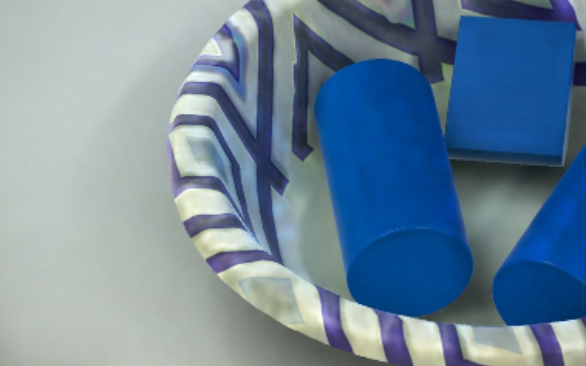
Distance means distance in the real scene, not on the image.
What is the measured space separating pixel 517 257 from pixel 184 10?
5.97 inches

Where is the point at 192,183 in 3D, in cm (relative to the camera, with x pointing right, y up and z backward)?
(-2.3, 0.0, -70.3)

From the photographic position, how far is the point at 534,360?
25.97 inches

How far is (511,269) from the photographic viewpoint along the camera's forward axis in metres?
0.694

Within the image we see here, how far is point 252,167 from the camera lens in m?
0.732

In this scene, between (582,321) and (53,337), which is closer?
(582,321)

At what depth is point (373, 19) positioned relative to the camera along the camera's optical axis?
0.760m

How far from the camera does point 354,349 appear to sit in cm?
66.6

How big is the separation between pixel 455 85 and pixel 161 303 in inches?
3.58

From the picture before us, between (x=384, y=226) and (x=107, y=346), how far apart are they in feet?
0.238

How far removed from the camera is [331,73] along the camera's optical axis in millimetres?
757

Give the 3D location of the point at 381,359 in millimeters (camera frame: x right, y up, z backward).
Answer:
(19, -38, -664)

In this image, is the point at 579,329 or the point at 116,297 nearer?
the point at 579,329

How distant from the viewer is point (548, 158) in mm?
739

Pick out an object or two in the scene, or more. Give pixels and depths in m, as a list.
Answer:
- blue cylinder [568,255]: 0.689 m
- blue block [526,122]: 0.743 m

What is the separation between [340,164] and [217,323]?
0.047 metres

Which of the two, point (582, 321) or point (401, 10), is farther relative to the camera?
point (401, 10)

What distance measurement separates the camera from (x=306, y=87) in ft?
2.468
